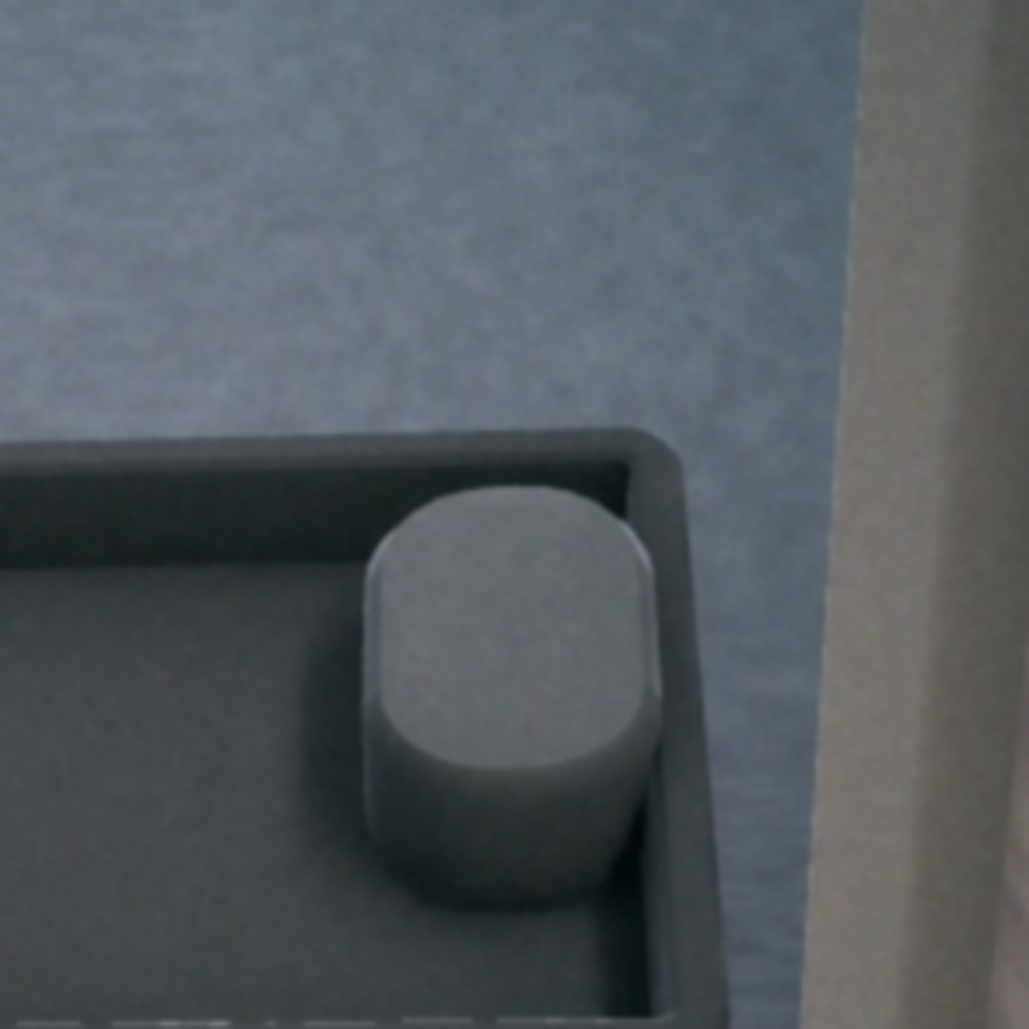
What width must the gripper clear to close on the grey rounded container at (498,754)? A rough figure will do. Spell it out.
Six centimetres
